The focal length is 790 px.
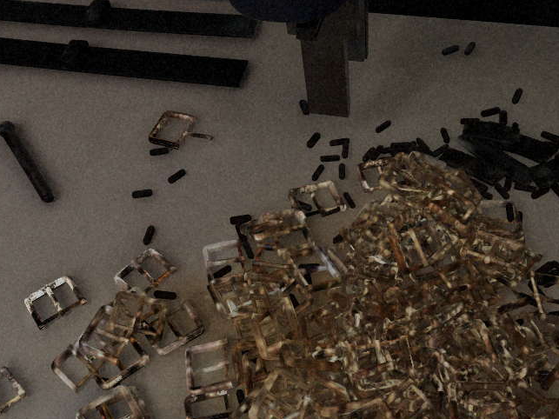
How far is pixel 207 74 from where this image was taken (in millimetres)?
444

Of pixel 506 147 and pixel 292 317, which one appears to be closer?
pixel 292 317

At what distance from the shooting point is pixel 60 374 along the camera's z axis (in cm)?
33.0

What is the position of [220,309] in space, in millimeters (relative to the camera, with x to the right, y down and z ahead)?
(-25, 43, 340)

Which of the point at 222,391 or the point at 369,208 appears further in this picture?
the point at 369,208

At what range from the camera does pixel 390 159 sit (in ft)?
1.29

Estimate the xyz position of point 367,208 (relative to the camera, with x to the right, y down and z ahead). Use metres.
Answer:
(0.041, -0.001, 0.375)

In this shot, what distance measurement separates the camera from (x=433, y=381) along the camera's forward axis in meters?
0.32

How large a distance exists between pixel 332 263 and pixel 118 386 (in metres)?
0.11

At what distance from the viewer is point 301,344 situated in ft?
1.07

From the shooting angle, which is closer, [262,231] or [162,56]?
[262,231]

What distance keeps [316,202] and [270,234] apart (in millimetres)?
36

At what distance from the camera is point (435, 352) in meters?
0.32

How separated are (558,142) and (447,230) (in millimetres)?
86

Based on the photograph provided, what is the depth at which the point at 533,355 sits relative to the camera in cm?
31.4

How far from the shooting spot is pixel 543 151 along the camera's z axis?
0.39m
